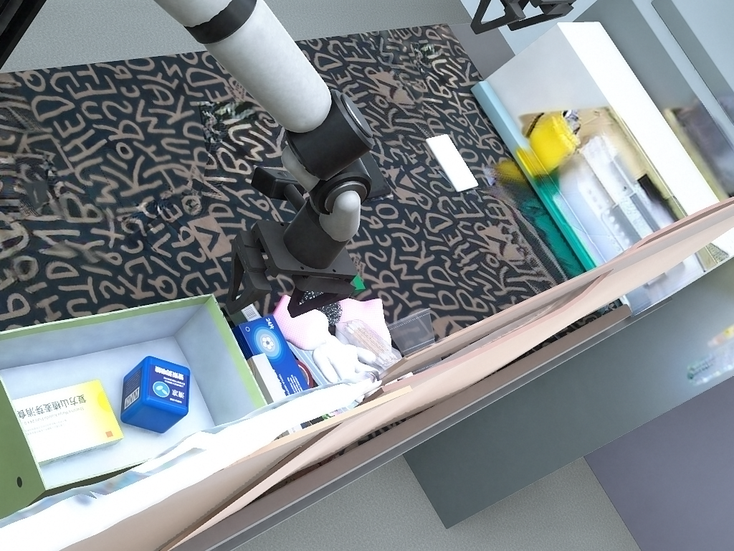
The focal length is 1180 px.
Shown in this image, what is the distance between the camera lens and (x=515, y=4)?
146.1 centimetres

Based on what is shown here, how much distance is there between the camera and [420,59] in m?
1.883

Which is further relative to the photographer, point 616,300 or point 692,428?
point 692,428

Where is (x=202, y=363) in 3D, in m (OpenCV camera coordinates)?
(-0.177, 0.094, 1.263)

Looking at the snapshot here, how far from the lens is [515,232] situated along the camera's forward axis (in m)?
1.803

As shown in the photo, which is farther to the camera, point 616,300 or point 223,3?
point 616,300

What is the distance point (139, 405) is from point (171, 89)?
491 millimetres

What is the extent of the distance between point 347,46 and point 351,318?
51.0 cm

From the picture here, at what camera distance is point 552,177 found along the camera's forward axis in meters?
1.895

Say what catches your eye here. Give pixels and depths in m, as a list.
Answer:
- white box (588, 92): 1.838 m
- blue plastic container (158, 407): 1.164 m

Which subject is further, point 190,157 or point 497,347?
point 190,157

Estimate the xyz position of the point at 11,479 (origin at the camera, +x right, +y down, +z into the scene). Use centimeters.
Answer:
(-31.4, 18.0, 104.0)

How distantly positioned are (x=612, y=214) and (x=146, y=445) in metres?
0.936

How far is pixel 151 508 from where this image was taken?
0.794m

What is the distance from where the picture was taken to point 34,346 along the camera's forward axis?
1.124 metres

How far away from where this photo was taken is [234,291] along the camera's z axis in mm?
1192

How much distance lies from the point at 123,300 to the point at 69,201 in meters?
0.129

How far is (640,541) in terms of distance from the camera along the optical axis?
2.814m
